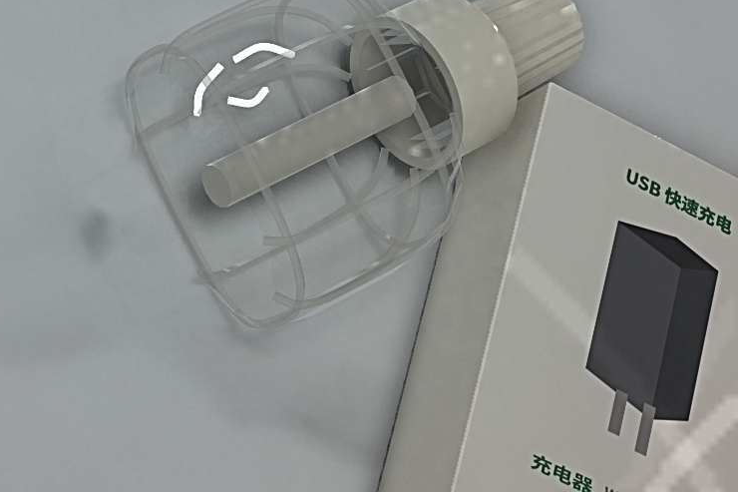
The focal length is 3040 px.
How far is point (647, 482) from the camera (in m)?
0.452
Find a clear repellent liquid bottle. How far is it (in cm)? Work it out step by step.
Location: (295, 124)
Endpoints: (236, 5), (374, 283)
Size in pixels = sqrt((374 - 236)^2 + (283 - 5)^2) = 310 px
True size ≈ 4.5 cm
Distance = focal length * true size / size in pixels = 3040 * 4.5 / 310 = 44.1 cm
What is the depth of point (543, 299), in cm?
45.4
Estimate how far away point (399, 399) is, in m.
0.465
